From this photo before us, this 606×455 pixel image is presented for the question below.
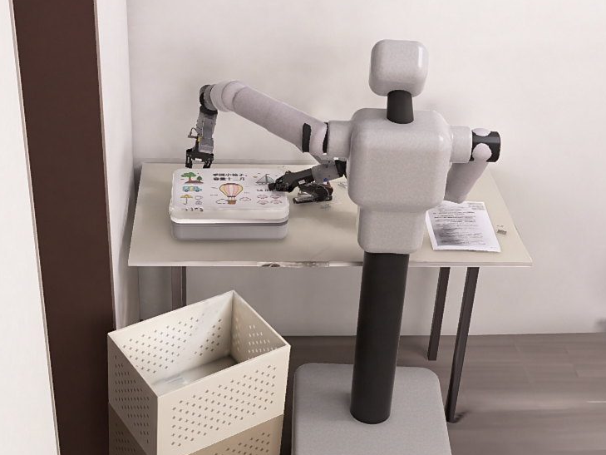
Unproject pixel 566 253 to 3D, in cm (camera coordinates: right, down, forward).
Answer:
(99.3, 9.7, 373.1)

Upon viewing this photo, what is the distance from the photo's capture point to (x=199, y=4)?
10.191 feet

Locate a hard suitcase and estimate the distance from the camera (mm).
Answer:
(228,205), 2961 mm

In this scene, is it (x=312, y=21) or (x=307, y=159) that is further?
(x=307, y=159)

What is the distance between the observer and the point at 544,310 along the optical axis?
12.697ft

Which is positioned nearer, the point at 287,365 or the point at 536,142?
the point at 287,365

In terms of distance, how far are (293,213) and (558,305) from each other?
4.240 feet

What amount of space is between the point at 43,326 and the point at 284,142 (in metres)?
1.773

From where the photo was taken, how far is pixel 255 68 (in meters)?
3.235

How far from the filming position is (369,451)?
116.99 inches

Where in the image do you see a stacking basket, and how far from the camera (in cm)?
[158,362], 282.4 cm

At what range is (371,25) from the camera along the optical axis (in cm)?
318.2

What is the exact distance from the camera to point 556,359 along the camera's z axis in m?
3.797

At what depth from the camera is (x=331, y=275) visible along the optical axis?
370.1cm

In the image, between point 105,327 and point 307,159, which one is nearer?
point 105,327

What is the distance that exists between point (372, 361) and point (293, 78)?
3.204 ft

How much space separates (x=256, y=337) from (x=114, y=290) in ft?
1.414

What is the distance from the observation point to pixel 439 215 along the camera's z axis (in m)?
3.184

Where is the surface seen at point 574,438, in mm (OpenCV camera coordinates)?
(939, 729, 3436)
